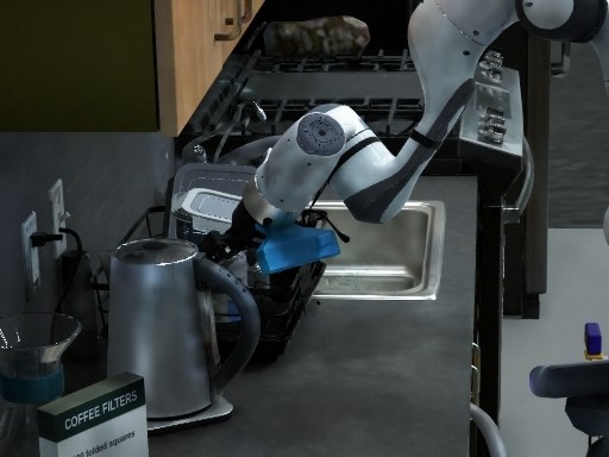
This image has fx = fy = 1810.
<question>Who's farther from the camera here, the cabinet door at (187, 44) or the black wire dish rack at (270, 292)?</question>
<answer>The black wire dish rack sits farther back.</answer>
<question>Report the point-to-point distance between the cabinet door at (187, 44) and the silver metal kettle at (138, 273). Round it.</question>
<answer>Roughly 0.5m in a straight line.</answer>
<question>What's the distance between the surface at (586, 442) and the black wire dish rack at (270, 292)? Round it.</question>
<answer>It comes to 2.0m.</answer>
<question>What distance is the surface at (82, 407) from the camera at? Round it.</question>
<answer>The camera is 2.1m from the surface at (82, 407).</answer>
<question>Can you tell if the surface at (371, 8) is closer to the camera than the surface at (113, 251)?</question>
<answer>no</answer>
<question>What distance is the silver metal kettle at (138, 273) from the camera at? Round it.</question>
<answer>2.4m.</answer>
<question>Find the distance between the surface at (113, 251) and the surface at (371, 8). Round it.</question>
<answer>It's about 2.0m.</answer>
